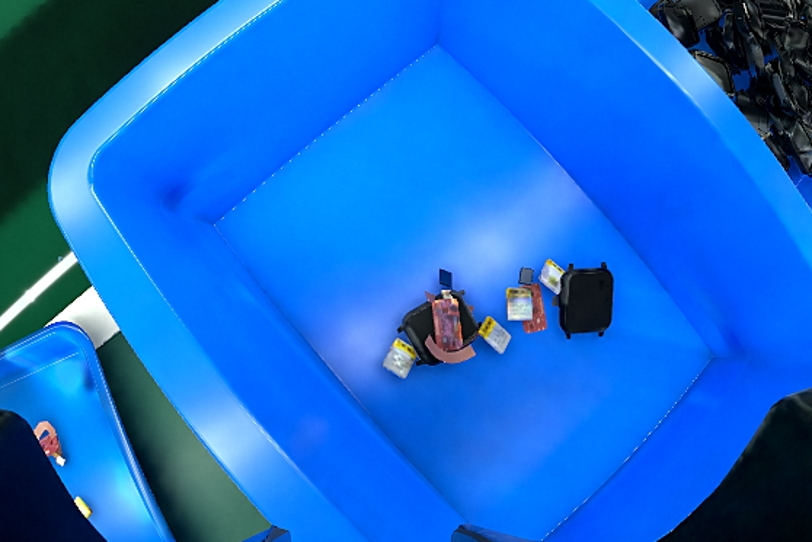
Up or down in image to aim the fingers at point <518, 127> - Up
TCP line-up move for point <674, 499> - Right by 18.3 cm / down by 9.8 cm
L/R offset from the gripper to point <518, 127> - Right by 11.4 cm
L/R of point <492, 526> w.r.t. gripper - Right
